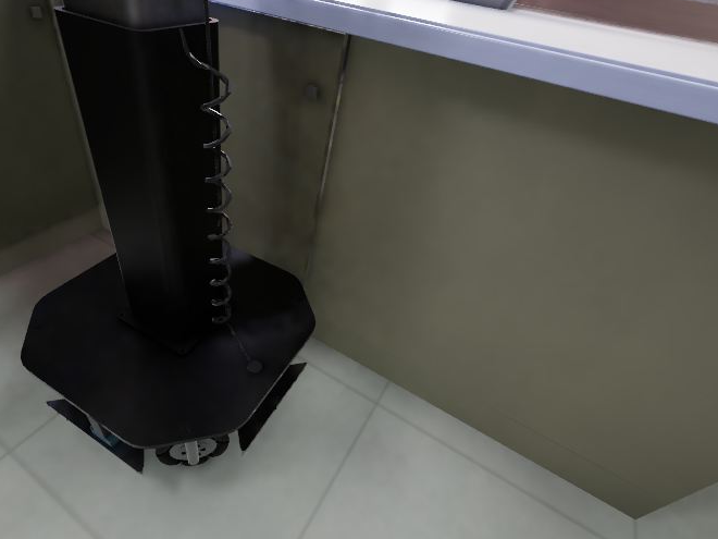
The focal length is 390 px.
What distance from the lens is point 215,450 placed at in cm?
75.2

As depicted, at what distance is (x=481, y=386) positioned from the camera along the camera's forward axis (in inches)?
37.64

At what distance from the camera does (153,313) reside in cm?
66.4

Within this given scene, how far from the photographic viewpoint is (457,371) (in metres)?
0.97

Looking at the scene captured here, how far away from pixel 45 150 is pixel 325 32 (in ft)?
2.96

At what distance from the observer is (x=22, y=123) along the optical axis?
0.92 meters

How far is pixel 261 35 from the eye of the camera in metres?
0.74

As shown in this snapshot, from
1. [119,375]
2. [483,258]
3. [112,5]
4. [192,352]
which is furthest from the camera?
[483,258]

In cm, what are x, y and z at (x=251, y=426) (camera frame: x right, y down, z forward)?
(-22.3, 31.9, 73.4)

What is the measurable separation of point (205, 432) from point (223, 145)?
653 millimetres

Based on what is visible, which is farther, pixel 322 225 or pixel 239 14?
pixel 322 225

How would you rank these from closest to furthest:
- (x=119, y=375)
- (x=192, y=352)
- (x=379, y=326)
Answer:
(x=119, y=375) < (x=192, y=352) < (x=379, y=326)

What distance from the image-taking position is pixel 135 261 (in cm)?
60.0

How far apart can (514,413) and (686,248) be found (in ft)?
1.57

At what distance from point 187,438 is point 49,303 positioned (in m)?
0.44

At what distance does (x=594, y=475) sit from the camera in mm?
945

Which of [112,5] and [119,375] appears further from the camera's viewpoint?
[119,375]

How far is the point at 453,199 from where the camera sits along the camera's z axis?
0.77m

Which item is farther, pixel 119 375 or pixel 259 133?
pixel 259 133

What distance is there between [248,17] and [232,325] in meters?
0.59

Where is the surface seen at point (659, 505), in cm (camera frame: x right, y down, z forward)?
(61.3, 50.4, 91.2)

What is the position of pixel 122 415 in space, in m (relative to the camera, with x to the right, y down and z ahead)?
(-0.396, 0.243, 0.565)

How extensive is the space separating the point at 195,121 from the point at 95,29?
0.14 meters
